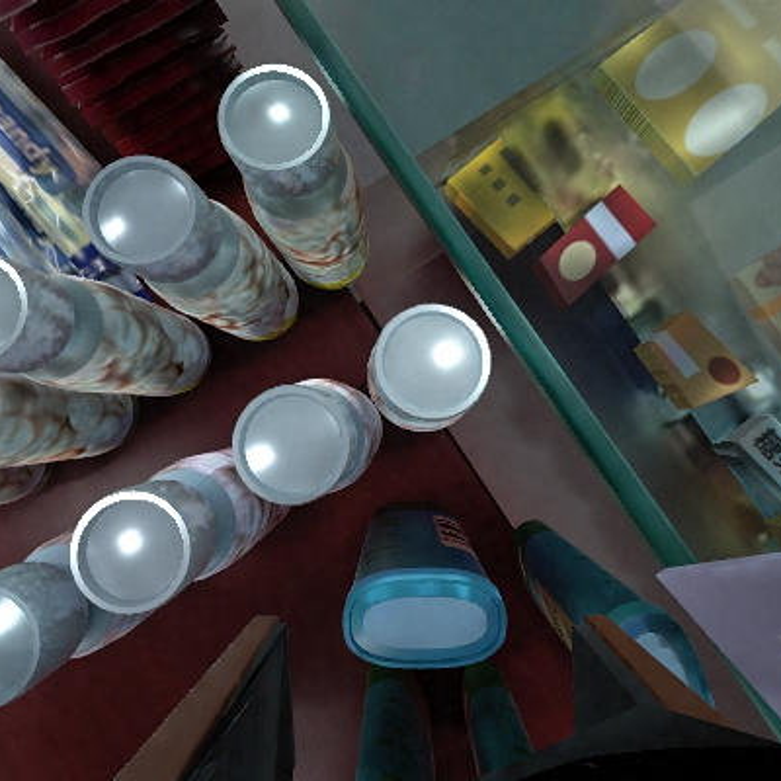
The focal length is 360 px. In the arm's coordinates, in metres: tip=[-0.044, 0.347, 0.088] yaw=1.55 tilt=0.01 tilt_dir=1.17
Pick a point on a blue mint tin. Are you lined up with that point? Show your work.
Blue mint tin: at (442, 590)
Going straight down, the gripper lands at: (423, 622)
Error right in the picture ≈ 0.005 m
Error up in the picture ≈ 0.007 m
Picture right, in the arm's axes = (cos(yaw), sin(yaw)) = (cos(1.55), sin(1.55)) = (0.021, 1.000)
Picture up, in the arm's axes = (-sin(yaw), cos(yaw)) = (-1.000, 0.021)
Move = error right × picture right + error up × picture up = 0.005 × (0.021, 1.000) + 0.007 × (-1.000, 0.021) = (-0.007, 0.005) m
Goal = tip + move = (-0.044, 0.347) + (-0.007, 0.005) = (-0.051, 0.352) m
Length of the move = √((-0.007)² + 0.005²) = 0.009 m
Lined up (within 0.02 m)? 0.009 < 0.02, so yes
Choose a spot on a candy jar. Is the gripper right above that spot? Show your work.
Candy jar: at (114, 360)
Going straight down, the gripper lands at: (423, 622)
Error right in the picture ≈ -0.094 m
Error up in the picture ≈ 0.067 m
Picture right, in the arm's axes = (cos(yaw), sin(yaw)) = (cos(1.55), sin(1.55)) = (0.021, 1.000)
Picture up, in the arm's axes = (-sin(yaw), cos(yaw)) = (-1.000, 0.021)
Move = error right × picture right + error up × picture up = -0.094 × (0.021, 1.000) + 0.067 × (-1.000, 0.021) = (-0.069, -0.093) m
Goal = tip + move = (-0.044, 0.347) + (-0.069, -0.093) = (-0.113, 0.254) m
Length of the move = √((-0.069)² + (-0.093)²) = 0.116 m
Lined up (within 0.02 m)? 0.116 ≥ 0.02, so no
